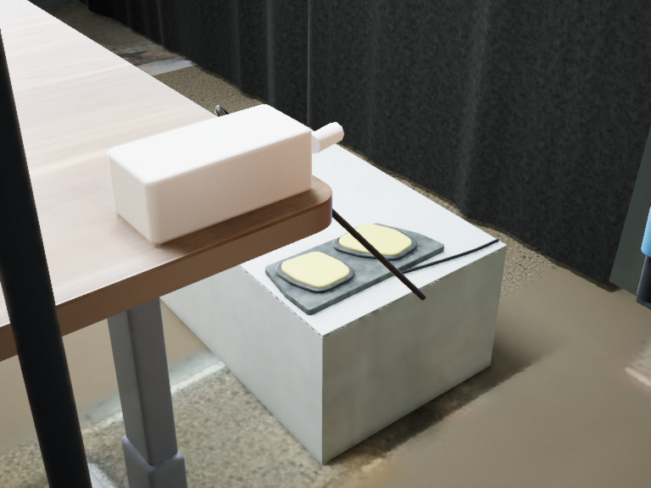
> At what distance from the camera does the spot at pixel (x=391, y=478) appear (meters)? Digits only.
1.53
> Is the spot at pixel (x=646, y=53) more in the foreground than the white power box located at (x=175, y=169)? Return a boolean.
False
> Is the spot at pixel (x=328, y=431) more than 0.8 metres from where the picture was taken? Return a boolean.
True
> Quick sanity check: the spot at pixel (x=235, y=467) more than 1 metre out from the camera? Return a boolean.
True
> Measure how far the spot at pixel (x=248, y=288) and the spot at pixel (x=493, y=97) are from each other. Give it in meters. Digits only.
0.85
